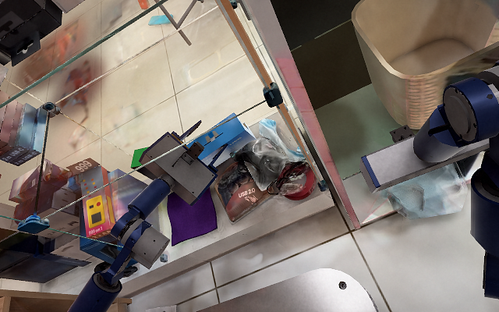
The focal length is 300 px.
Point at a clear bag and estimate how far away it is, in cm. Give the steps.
Position in the image: (274, 159)
Endpoints: (247, 143), (278, 177)
Size in the image = √((278 − 247)² + (177 − 143)²) = 46 px
Physical size ≈ 13.1 cm
Depth = focal length × physical size / size in the image = 300 × 13.1 / 46 = 85.4 cm
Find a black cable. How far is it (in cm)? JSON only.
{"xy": [286, 177], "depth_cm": 80.0}
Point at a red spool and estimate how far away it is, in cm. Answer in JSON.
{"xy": [308, 185], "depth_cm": 78.7}
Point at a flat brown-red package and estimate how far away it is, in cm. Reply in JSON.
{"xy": [243, 198], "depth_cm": 81.7}
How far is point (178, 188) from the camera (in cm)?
65.6
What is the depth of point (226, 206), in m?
0.835
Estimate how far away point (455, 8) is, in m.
0.566
